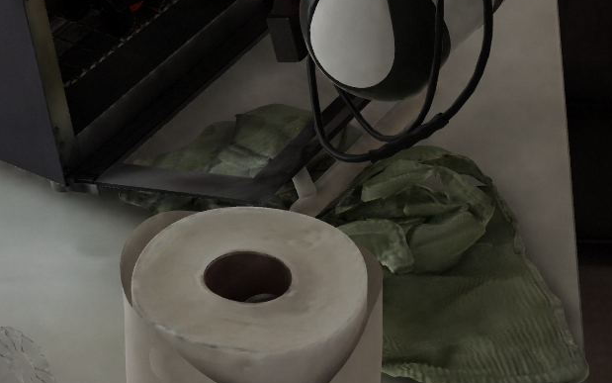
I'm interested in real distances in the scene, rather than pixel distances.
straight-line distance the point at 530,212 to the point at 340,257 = 0.51 m
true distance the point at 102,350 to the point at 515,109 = 0.41 m
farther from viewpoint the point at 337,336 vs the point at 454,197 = The point at 454,197
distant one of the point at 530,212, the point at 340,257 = The point at 530,212
